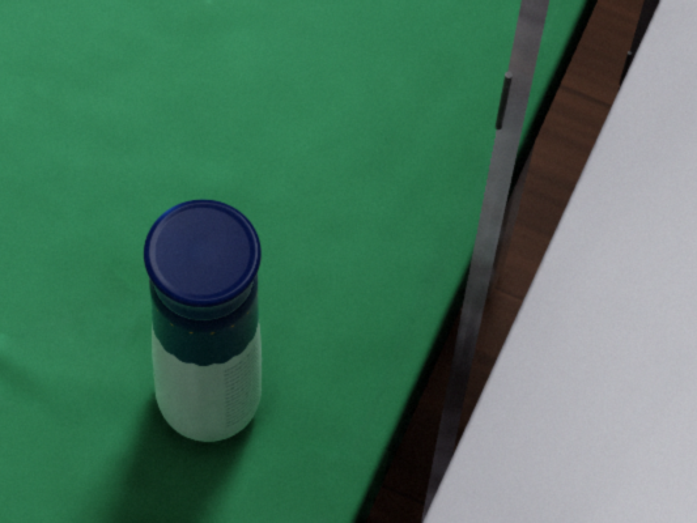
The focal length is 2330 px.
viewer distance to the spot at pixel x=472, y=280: 1164 millimeters
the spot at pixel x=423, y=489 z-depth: 1885 millimeters
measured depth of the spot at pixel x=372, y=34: 1195 millimeters
